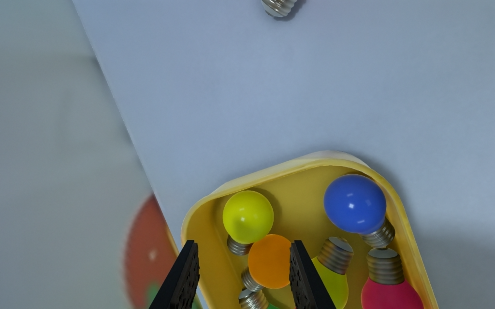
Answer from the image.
| sideways move to the blue light bulb at (348, 210) | right by 7.1 cm |
| distance from camera to the blue light bulb at (348, 210) | 17.0 cm |
| left or right from the fingertips to the surface at (198, 230) | left |
| gripper aim correction toward the surface at (224, 265) | left by 2.1 cm, down by 6.5 cm |
